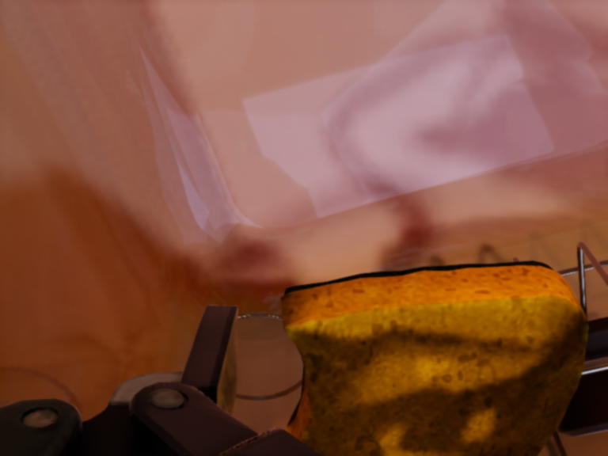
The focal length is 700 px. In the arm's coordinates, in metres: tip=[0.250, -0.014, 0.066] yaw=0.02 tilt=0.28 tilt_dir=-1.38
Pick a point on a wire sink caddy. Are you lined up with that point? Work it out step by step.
Wire sink caddy: at (582, 248)
Going straight down, the gripper lands at: (413, 318)
Offset right in the picture ≈ 0.072 m
Offset up in the picture ≈ -0.020 m (measured parallel to the ground, though from here the point appears above the landing spot)
Picture right, in the arm's axes = (cos(yaw), sin(yaw)) = (cos(0.02), sin(0.02)) = (1.000, 0.020)
Picture up, in the arm's axes = (-sin(yaw), cos(yaw)) = (-0.020, 1.000)
Move = offset right × picture right + offset up × picture up = 0.072 × (1.000, 0.020) + (-0.020) × (-0.020, 1.000) = (0.072, -0.019) m
Target = tip + move = (0.250, -0.014) + (0.072, -0.019) = (0.322, -0.033) m
Length of the move = √(0.072² + (-0.019)²) = 0.074 m
Lined up (within 0.02 m)? 0.074 ≥ 0.02, so no
